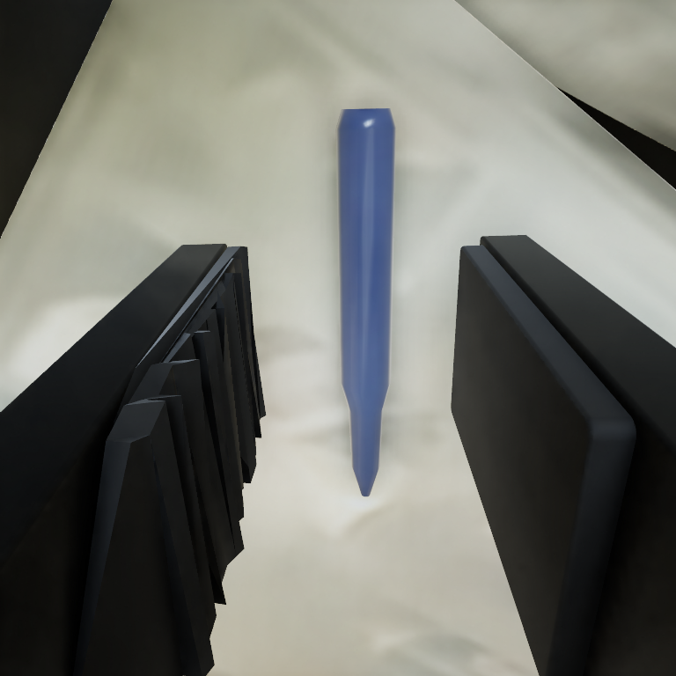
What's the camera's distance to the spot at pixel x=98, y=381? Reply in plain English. In this image, the depth of the spot at pixel x=98, y=381 is roughly 4.3 cm.
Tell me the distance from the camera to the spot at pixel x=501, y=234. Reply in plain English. By my estimate, the spot at pixel x=501, y=234 is 10.4 cm from the camera.
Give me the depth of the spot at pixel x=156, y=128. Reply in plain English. In this image, the depth of the spot at pixel x=156, y=128 is roughly 9.8 cm.
